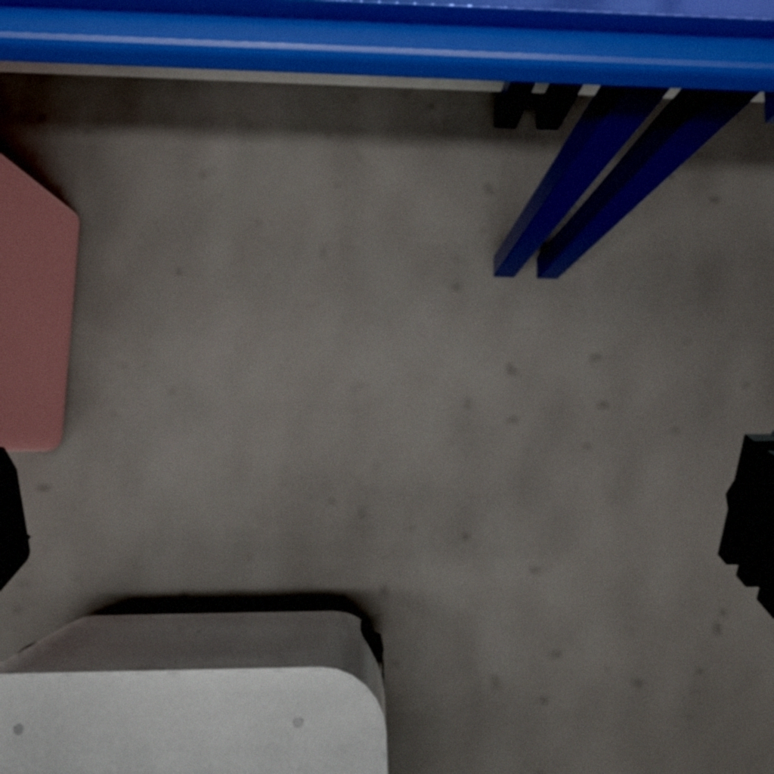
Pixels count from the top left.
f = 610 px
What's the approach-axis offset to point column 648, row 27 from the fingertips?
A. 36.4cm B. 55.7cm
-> A
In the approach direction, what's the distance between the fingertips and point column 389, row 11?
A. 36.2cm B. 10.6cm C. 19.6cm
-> A
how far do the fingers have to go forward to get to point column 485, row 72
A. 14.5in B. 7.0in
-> A
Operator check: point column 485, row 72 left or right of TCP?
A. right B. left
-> A
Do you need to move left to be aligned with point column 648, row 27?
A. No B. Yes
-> A
